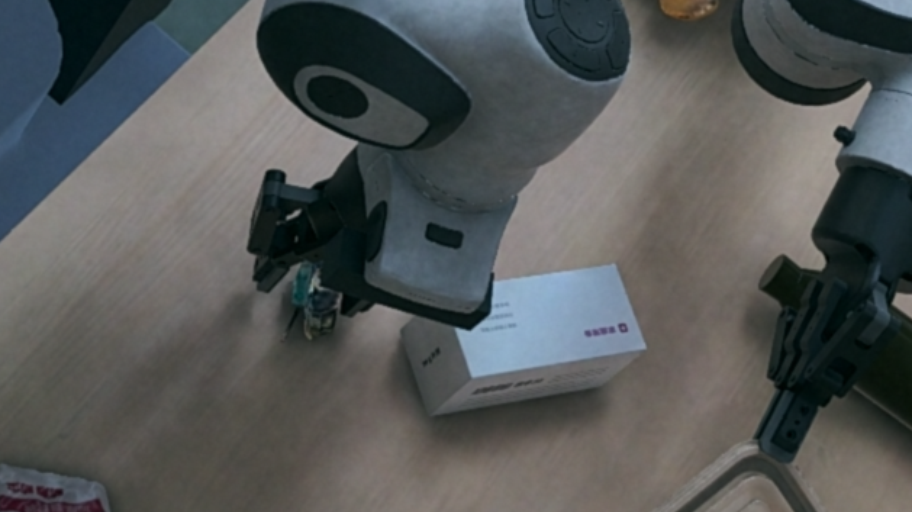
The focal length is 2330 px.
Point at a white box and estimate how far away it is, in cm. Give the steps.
Location: (553, 338)
Opposite edges: (409, 358), (634, 319)
Apparent size = sqrt((634 - 409)^2 + (358 - 319)^2) = 228 px
Actual size ≈ 14.4 cm
Depth = focal length * actual size / apparent size = 2330 * 14.4 / 228 = 147.2 cm
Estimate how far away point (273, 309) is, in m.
1.412
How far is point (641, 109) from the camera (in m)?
1.643
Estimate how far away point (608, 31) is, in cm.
116.5
